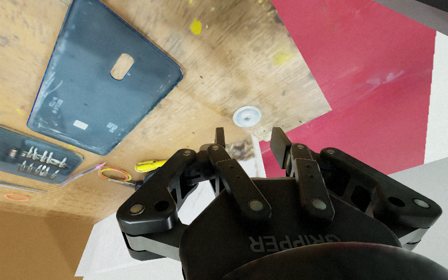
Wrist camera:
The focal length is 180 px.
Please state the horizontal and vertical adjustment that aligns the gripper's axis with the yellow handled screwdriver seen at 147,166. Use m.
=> Aiming the tool tip at the yellow handled screwdriver seen at 147,166 without moving forward requires 0.123m to the left and 0.069m down.
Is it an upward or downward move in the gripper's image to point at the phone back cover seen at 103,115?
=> Going by the hand-eye camera, the hand must shift toward the phone back cover up.
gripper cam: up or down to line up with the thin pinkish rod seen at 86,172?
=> Judging by the wrist camera, the tool tip reaches alignment with the thin pinkish rod seen at 86,172 by moving down.
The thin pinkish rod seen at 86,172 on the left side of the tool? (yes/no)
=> Yes.
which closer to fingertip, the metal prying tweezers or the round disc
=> The jaws are nearer to one of the metal prying tweezers and the round disc, namely the round disc.
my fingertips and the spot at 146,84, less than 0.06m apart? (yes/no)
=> No.
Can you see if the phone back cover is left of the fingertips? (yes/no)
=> Yes.
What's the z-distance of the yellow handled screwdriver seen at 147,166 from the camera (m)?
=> The yellow handled screwdriver seen at 147,166 has a depth from the camera of 0.242m.
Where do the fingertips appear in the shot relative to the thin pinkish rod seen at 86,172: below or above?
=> In the shot, the fingertips are above the thin pinkish rod seen at 86,172.
